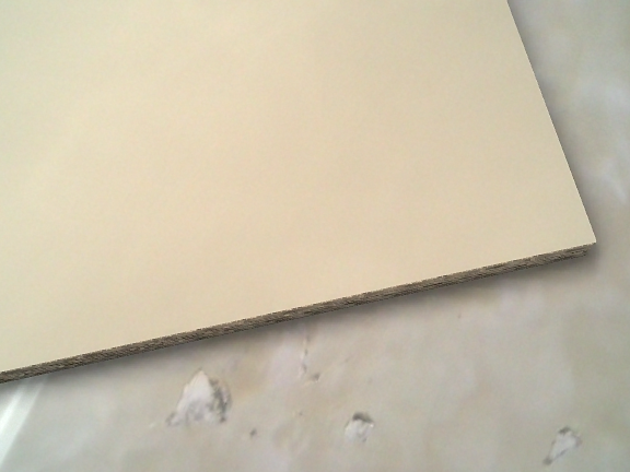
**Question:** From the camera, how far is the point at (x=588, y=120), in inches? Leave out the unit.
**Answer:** 10.4

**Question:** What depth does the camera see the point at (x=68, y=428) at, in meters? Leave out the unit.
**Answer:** 0.228

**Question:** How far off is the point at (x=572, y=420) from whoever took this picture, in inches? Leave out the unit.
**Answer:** 9.1

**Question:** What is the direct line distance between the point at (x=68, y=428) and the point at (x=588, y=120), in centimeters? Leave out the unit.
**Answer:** 17.6

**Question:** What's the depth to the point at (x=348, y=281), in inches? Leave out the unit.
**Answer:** 9.1

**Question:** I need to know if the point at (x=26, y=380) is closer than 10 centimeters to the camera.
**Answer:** No

